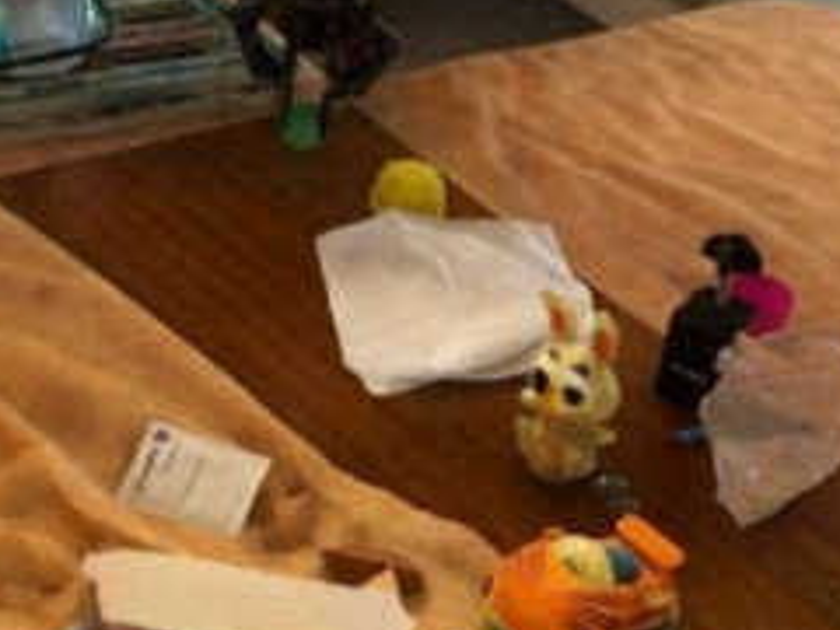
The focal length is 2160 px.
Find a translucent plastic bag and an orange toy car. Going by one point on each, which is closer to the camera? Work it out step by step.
Translucent plastic bag: pixel (810, 411), depth: about 147.6 cm
Orange toy car: pixel (593, 607), depth: about 123.7 cm
Compare the depths: 123.7 < 147.6
Answer: orange toy car
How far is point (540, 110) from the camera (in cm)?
186.0
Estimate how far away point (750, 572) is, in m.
1.388
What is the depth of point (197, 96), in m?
1.864
